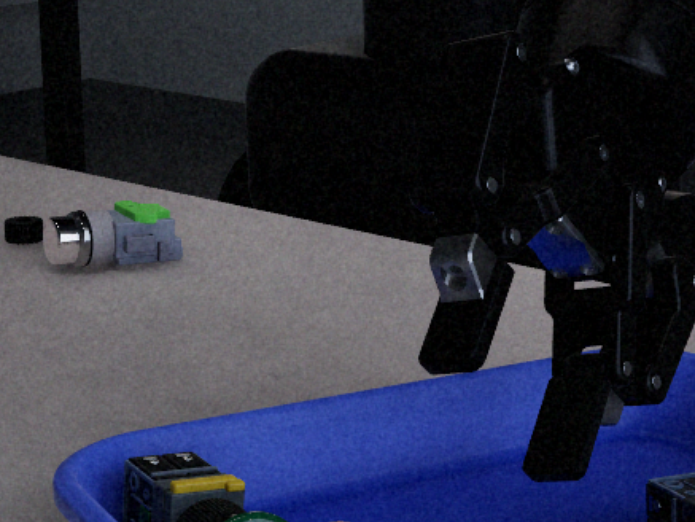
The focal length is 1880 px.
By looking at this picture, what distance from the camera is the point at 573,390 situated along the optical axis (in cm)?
61.9

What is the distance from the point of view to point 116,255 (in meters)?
1.015

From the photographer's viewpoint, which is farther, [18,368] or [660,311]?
[18,368]

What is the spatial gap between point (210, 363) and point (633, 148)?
287mm

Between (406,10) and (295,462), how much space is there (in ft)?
1.808

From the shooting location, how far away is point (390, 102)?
1193 millimetres

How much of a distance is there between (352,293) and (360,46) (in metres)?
0.344

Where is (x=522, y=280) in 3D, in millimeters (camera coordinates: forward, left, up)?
(994, -93, -11)

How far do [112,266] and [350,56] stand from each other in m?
0.288

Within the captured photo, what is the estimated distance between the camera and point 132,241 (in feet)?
3.318

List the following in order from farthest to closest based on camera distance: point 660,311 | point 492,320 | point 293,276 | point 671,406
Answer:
point 293,276 → point 671,406 → point 660,311 → point 492,320

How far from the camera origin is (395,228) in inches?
47.70

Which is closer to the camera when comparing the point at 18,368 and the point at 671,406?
the point at 671,406

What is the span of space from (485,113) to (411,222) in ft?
2.059

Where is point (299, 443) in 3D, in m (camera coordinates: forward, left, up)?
(0.701, 0.018, -0.068)

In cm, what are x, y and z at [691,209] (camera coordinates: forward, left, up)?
(116.8, -21.4, 3.2)

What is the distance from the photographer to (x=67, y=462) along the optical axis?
650 mm

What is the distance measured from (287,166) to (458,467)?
21.92 inches

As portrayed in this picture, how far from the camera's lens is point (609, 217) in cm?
62.6

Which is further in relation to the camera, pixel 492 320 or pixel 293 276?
pixel 293 276

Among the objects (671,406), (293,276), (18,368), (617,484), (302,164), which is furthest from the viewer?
(302,164)

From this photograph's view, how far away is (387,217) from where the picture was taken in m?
1.213

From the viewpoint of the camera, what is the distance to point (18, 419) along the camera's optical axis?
794 mm
